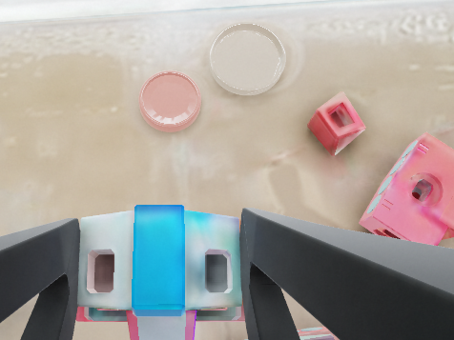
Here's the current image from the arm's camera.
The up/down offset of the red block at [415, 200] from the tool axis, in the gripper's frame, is 3.1 centimeters down.
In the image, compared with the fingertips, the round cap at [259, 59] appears higher.
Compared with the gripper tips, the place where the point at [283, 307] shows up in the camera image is lower.
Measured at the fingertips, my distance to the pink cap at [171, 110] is 13.7 centimeters.
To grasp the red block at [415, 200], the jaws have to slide right.
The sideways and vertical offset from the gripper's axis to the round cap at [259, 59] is 5.0 centimeters to the right and 1.9 centimeters up.
